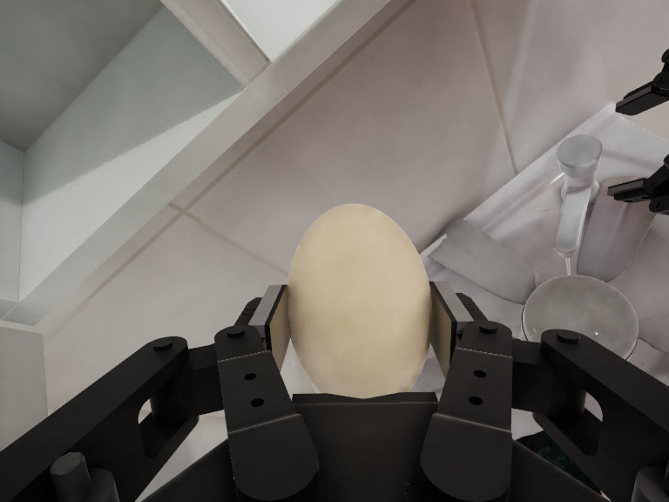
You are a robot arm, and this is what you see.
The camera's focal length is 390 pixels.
> From the camera's point of view, is the white tap knob located at x=576, y=157 or the pale yellow bar soap located at x=363, y=353 farther away?
the white tap knob
> From the camera's point of view, is the surface at x=376, y=443 or the surface at x=224, y=349 farther away?
the surface at x=224, y=349
> From the camera's point of view, is the surface at x=627, y=281 or the surface at x=26, y=466 farther away?
the surface at x=627, y=281
